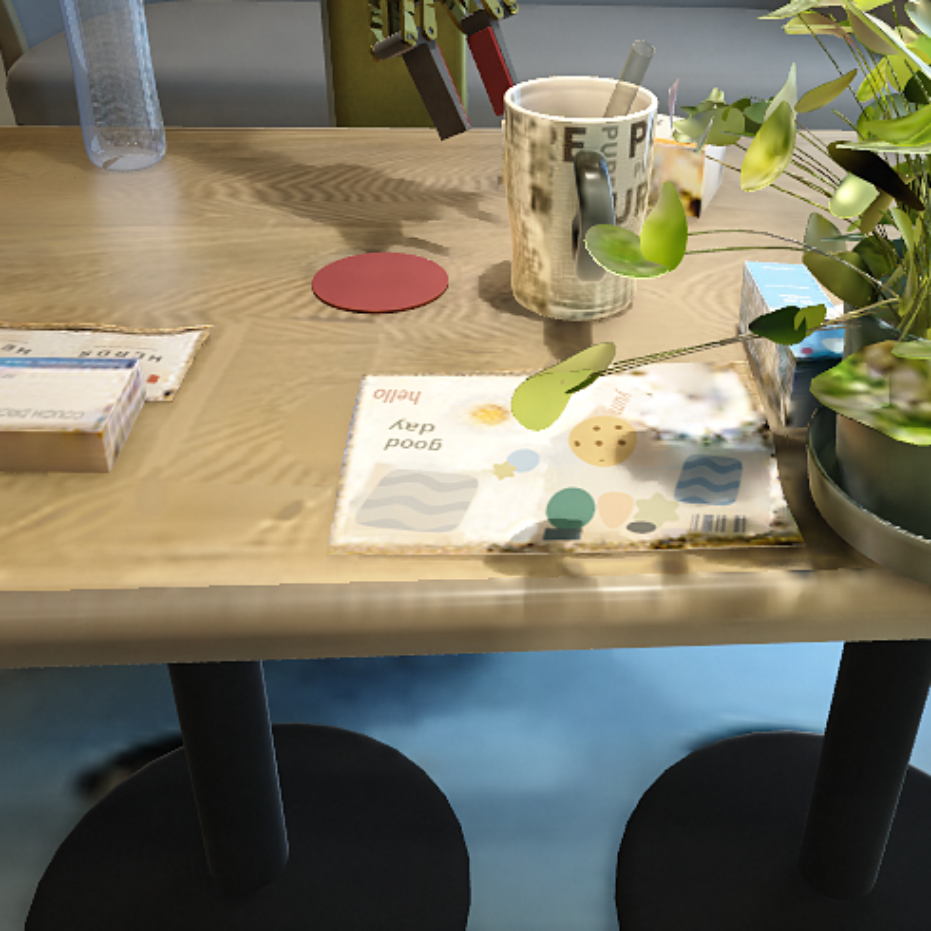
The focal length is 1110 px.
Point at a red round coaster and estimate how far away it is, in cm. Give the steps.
Position in the image: (411, 276)
Edge pixels: (312, 283), (448, 283)
Size in the image = 448 - 312 = 136 px
True size ~ 8.8 cm
Depth = focal length * true size / size in the image = 1110 * 8.8 / 136 = 71.8 cm
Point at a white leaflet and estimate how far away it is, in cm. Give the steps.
Position in the image: (455, 439)
Edge pixels: (342, 468), (774, 453)
Size in the image = sqrt((774 - 342)**2 + (468 - 453)**2) = 432 px
True size ~ 21.7 cm
Depth = focal length * true size / size in the image = 1110 * 21.7 / 432 = 55.8 cm
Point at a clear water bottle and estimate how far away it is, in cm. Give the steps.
Position in the image: (103, 6)
Edge pixels: (67, 45), (146, 32)
Size in the image = sqrt((146 - 67)**2 + (45 - 32)**2) = 80 px
True size ~ 5.9 cm
Depth = focal length * true size / size in the image = 1110 * 5.9 / 80 = 81.9 cm
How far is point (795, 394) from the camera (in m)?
0.57
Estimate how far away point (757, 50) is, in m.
2.16
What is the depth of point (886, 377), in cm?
41.0
